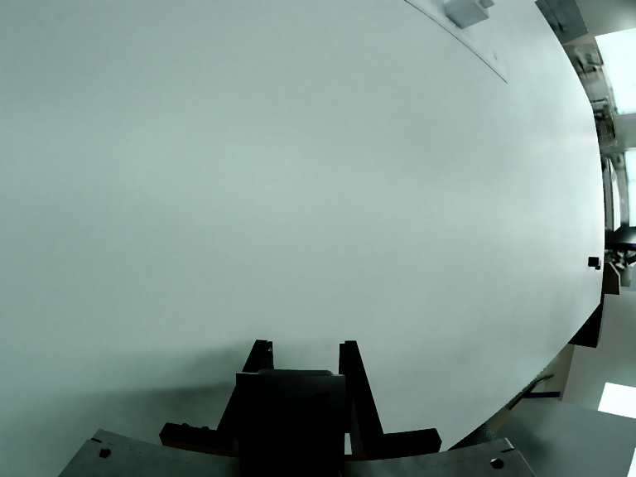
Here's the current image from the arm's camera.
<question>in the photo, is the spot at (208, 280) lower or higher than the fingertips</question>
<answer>Higher</answer>
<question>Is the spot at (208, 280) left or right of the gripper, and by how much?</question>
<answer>60mm left</answer>
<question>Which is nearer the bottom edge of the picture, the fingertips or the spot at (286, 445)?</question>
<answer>The spot at (286, 445)</answer>
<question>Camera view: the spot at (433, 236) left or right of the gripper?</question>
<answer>Right</answer>
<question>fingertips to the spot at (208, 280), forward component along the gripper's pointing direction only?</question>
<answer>Approximately 20mm</answer>
